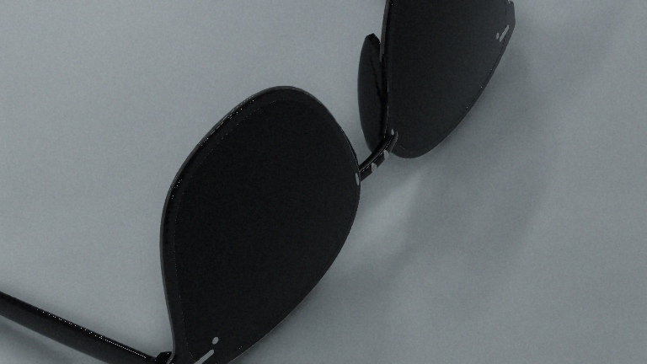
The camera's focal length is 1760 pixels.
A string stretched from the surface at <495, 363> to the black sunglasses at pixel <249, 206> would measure 6.8 cm.
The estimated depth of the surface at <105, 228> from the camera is 42.5 cm.
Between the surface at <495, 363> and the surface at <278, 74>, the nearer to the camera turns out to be the surface at <495, 363>.
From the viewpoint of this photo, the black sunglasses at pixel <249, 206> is 38.1 cm away.
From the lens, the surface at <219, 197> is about 37.3 cm away.
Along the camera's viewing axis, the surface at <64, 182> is 43.5 cm out.
